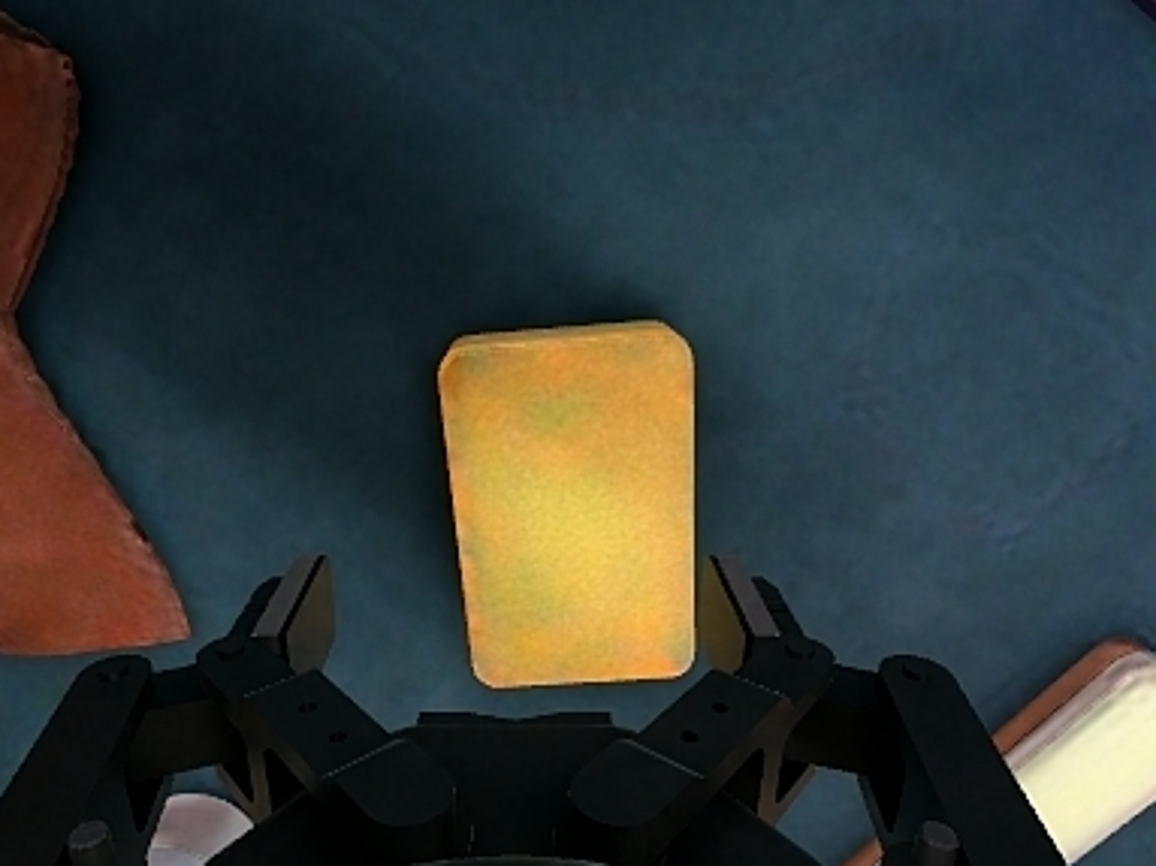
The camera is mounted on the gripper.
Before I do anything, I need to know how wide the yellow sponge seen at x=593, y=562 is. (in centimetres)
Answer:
Roughly 6.9 centimetres.
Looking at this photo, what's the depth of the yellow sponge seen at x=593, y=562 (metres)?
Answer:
The yellow sponge seen at x=593, y=562 sits about 0.249 metres away.
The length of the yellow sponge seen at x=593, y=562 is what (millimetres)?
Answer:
My estimate is 109 millimetres.
